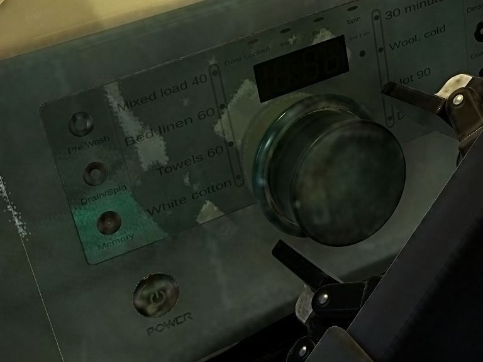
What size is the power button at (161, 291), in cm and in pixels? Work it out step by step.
True span ~ 1.8 cm
Endpoints: (134, 306), (177, 284)
Span in the image = sqrt((177 - 134)**2 + (306 - 284)**2) = 48 px
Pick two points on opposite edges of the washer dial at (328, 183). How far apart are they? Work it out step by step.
True span ~ 4.9 cm
Endpoints: (293, 221), (384, 126)
Span in the image = sqrt((384 - 293)**2 + (221 - 126)**2) = 132 px
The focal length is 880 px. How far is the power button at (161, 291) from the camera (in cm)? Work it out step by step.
Distance from the camera = focal length * true span / span in the image = 880 * 1.8 / 48 = 33.0 cm
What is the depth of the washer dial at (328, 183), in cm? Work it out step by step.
Distance from the camera = focal length * true span / span in the image = 880 * 4.9 / 132 = 32.7 cm
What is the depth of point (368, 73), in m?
0.348
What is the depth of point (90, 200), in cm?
31.5
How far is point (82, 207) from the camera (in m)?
0.315
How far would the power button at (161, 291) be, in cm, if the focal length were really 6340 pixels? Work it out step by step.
Distance from the camera = focal length * true span / span in the image = 6340 * 1.8 / 48 = 237.8 cm
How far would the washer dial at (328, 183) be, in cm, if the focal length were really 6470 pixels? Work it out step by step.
Distance from the camera = focal length * true span / span in the image = 6470 * 4.9 / 132 = 240.2 cm
